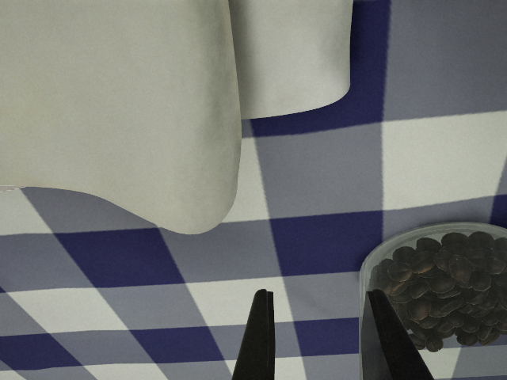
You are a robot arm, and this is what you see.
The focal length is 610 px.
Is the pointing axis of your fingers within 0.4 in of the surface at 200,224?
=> no
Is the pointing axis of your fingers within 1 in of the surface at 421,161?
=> no
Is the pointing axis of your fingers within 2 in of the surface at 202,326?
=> no
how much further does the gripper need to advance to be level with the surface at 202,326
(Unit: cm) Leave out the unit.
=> 13.7
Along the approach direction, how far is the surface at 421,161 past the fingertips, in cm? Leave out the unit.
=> 8.8
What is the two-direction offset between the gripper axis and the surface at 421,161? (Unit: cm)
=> 4.2 right; 1.5 down
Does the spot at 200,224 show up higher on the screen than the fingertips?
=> yes
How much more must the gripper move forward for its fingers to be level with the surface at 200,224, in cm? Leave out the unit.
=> 3.9
